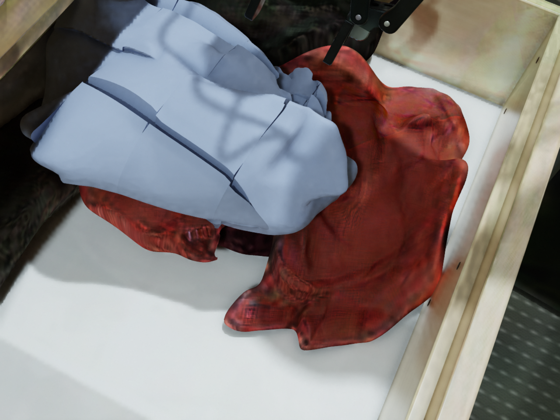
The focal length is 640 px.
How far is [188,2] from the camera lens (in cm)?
54.8

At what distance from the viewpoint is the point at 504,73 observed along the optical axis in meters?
0.703

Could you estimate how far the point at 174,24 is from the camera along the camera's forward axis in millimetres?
520

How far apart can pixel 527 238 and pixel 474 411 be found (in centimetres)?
76.8

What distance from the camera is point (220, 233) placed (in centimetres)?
57.3

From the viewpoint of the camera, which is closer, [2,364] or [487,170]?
[2,364]

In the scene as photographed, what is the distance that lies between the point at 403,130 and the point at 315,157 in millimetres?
215

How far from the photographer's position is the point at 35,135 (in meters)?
0.476

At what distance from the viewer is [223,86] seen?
495 mm

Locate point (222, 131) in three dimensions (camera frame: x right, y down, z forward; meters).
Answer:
(-0.041, -0.057, 0.464)

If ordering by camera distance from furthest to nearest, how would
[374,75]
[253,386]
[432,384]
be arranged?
[374,75], [253,386], [432,384]

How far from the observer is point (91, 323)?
580mm

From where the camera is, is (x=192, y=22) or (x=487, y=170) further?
(x=487, y=170)

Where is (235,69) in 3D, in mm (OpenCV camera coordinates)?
(-36, -114, 518)

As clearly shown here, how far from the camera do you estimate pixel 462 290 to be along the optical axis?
0.470m

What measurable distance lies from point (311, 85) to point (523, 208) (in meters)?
0.203

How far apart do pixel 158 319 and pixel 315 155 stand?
222 millimetres
